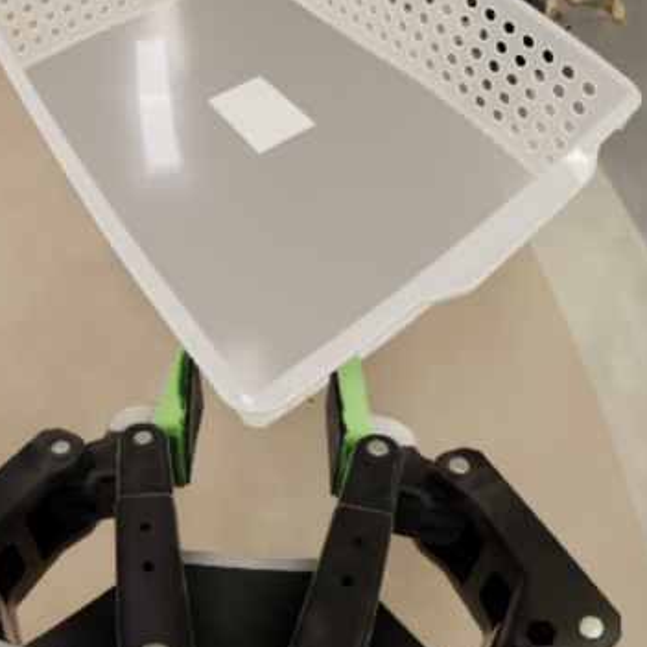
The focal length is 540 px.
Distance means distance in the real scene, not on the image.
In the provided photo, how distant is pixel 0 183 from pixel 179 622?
0.347 meters

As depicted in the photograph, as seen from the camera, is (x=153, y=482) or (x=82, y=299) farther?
(x=82, y=299)

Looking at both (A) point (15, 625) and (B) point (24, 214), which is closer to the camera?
(A) point (15, 625)

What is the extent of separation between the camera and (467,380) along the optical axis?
292 millimetres

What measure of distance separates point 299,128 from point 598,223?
1526 mm

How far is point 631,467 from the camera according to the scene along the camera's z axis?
3.925 ft

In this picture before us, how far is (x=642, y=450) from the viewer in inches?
47.87

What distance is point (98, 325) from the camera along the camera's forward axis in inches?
11.21

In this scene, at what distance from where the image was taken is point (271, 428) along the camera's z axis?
0.890 feet

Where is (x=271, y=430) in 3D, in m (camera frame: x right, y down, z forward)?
(-0.025, 0.054, 0.271)

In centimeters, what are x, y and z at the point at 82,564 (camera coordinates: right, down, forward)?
(-11.3, 12.3, 23.1)

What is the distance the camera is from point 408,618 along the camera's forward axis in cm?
23.7

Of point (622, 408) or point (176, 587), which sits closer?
point (176, 587)

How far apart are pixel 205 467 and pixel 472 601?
17.6 cm

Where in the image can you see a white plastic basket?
[282,168]

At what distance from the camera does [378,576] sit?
88mm

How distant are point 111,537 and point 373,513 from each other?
0.191 m

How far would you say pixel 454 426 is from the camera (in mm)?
280
